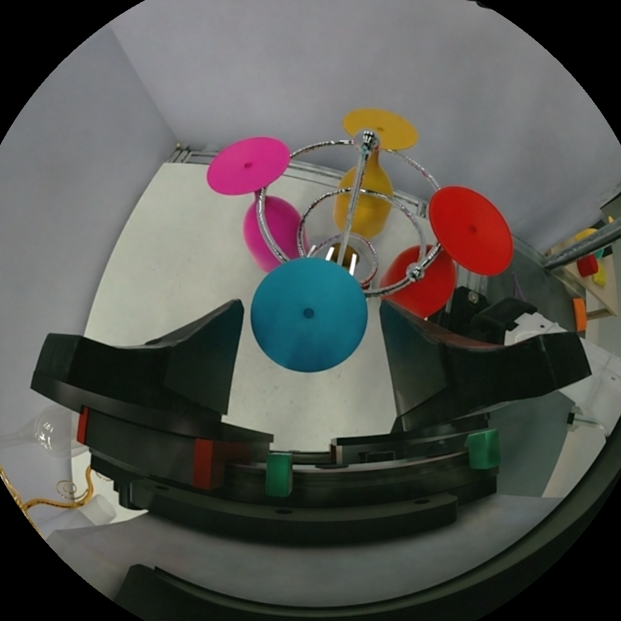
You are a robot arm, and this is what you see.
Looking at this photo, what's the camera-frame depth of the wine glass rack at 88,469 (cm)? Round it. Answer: 20 centimeters
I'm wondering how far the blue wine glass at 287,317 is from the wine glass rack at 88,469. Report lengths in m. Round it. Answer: 0.40 meters
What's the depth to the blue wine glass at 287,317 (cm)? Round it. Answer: 16 centimeters
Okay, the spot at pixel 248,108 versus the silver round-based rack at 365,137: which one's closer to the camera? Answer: the silver round-based rack at 365,137
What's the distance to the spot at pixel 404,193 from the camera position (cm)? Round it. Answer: 48 centimeters
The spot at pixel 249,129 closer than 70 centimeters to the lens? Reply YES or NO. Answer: YES
